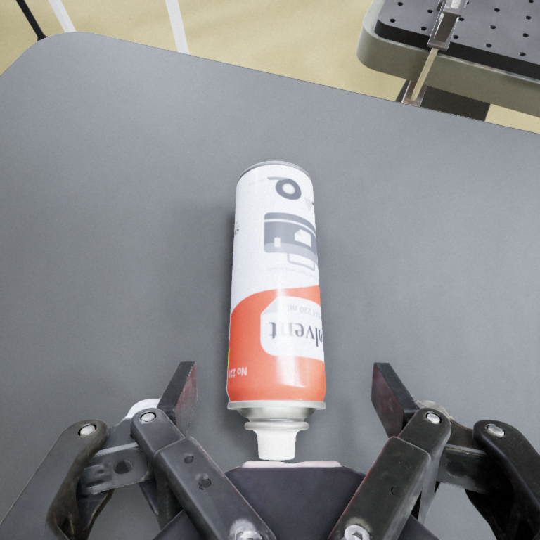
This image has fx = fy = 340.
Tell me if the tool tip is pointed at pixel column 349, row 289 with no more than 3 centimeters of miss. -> no
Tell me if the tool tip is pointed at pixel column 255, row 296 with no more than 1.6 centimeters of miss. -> no
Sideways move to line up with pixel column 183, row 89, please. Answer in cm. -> 8.6 centimeters to the left
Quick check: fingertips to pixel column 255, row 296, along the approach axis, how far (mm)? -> approx. 6 millimeters
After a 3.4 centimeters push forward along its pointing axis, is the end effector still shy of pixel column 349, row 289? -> yes
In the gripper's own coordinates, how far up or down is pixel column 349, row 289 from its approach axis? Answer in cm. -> 2.2 centimeters up
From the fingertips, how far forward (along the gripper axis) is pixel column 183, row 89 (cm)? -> approx. 18.4 centimeters
